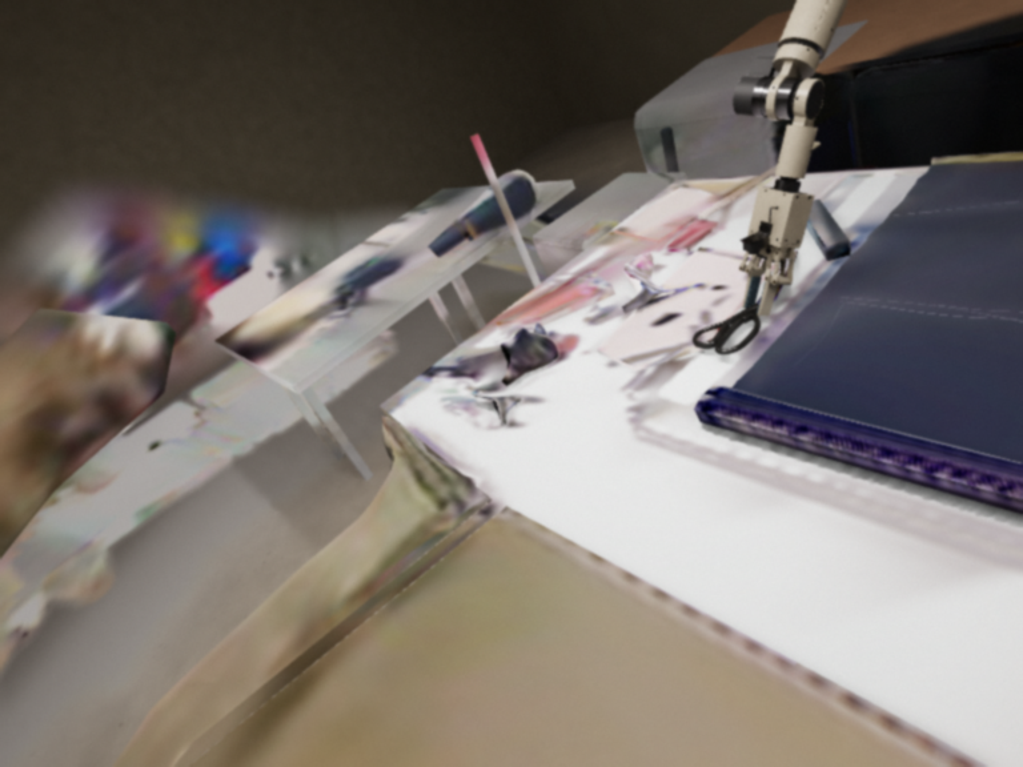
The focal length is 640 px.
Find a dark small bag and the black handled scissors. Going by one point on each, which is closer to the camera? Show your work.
Dark small bag: pixel (526, 358), depth ≈ 122.4 cm
Black handled scissors: pixel (734, 321), depth ≈ 107.9 cm
Depths: 107.9 < 122.4
Answer: black handled scissors
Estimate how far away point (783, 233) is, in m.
0.980
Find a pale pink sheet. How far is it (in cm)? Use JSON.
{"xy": [649, 342], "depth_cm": 113.7}
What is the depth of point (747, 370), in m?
0.953
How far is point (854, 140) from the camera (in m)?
2.187
